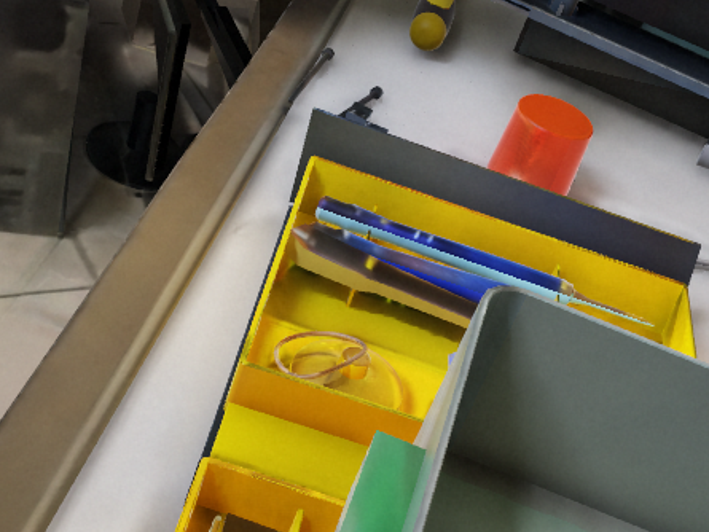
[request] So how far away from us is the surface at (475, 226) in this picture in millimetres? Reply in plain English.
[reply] That's 440 mm.
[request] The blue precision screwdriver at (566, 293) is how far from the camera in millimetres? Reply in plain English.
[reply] Approximately 423 mm.
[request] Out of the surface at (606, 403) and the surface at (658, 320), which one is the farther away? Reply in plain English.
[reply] That's the surface at (658, 320).
